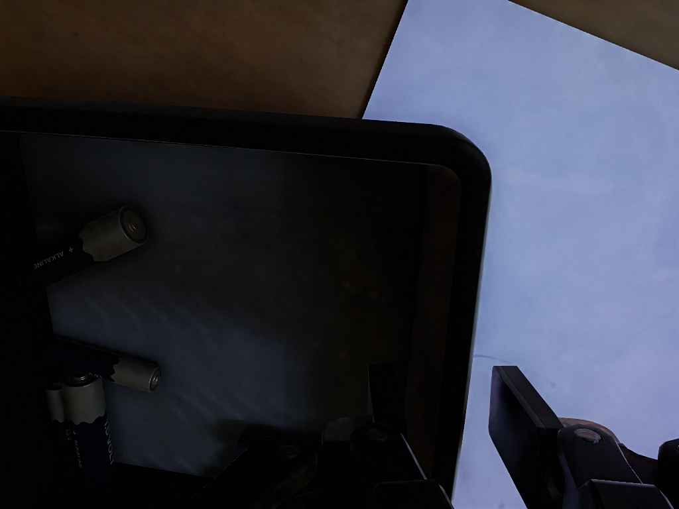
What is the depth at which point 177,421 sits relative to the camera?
0.229 meters

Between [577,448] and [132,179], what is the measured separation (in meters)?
0.156

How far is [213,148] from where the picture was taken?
0.184 meters

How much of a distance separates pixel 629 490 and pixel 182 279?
0.154 m

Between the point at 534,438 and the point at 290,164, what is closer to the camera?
the point at 534,438

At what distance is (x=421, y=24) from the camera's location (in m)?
0.162

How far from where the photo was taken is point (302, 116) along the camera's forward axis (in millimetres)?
132

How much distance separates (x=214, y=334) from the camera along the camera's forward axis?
210 mm

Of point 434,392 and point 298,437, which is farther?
point 298,437

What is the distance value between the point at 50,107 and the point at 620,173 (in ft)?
0.510

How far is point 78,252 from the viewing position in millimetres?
191

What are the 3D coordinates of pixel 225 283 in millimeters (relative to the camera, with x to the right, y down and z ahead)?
(-40, 10, 201)

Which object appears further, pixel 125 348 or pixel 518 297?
pixel 125 348

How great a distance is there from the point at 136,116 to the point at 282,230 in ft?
0.224

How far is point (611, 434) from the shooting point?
12.8 centimetres

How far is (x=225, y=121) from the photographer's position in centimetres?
13.0

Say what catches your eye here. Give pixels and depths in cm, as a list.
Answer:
- battery (66,262): 19.3 cm

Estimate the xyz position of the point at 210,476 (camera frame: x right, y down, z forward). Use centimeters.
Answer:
(-5.4, 9.2, 23.7)
